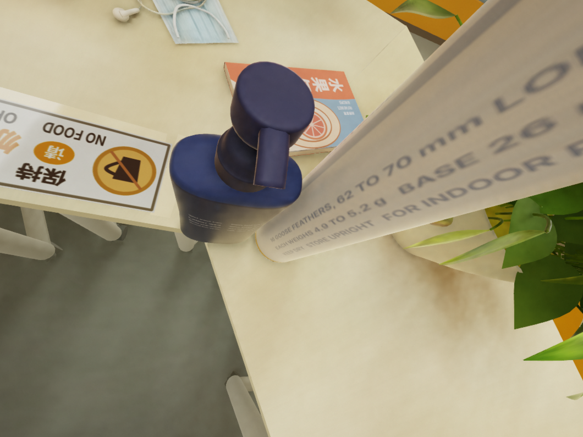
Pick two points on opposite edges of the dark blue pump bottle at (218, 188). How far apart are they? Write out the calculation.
True size: about 7.4 cm
Endpoints: (172, 185), (299, 195)
Size in pixels = sqrt((299 - 172)^2 + (195 - 185)^2) = 127 px
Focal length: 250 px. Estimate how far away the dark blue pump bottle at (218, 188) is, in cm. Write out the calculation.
Distance from the camera = focal length * true size / size in pixels = 250 * 7.4 / 127 = 14.6 cm
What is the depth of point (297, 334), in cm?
30.4
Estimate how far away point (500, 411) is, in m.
0.41
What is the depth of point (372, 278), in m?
0.38
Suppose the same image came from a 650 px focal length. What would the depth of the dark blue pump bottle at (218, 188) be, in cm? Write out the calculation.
Distance from the camera = focal length * true size / size in pixels = 650 * 7.4 / 127 = 37.9 cm
